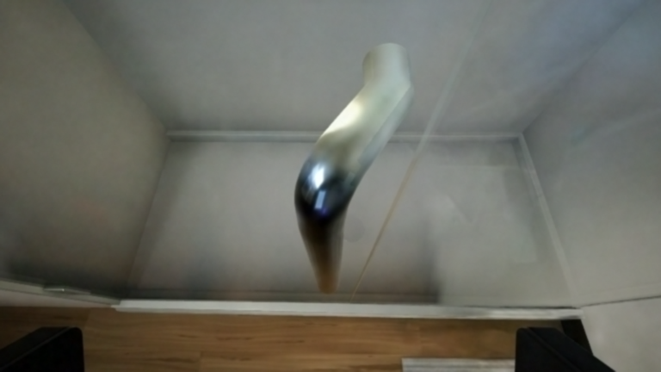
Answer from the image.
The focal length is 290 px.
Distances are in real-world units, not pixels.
- How far is the spot at pixel (268, 366) located from the spot at pixel (385, 102)?
- 45.1 inches
- I'm wondering how far the spot at pixel (461, 330) is from the spot at pixel (267, 334).
- 27.6 inches
- I want to know how far the spot at pixel (417, 334) is from the camera.
- 41.5 inches
- I'd like the distance from the camera to the spot at pixel (385, 102).
- 3.8 inches
- I'd like the distance from the camera to the spot at pixel (268, 366).
- 39.9 inches
- Tell me: the spot at pixel (370, 130) or the spot at pixel (461, 330), which is nearer the camera?
- the spot at pixel (370, 130)
- Estimate the camera's range to the spot at pixel (267, 334).
- 41.6 inches
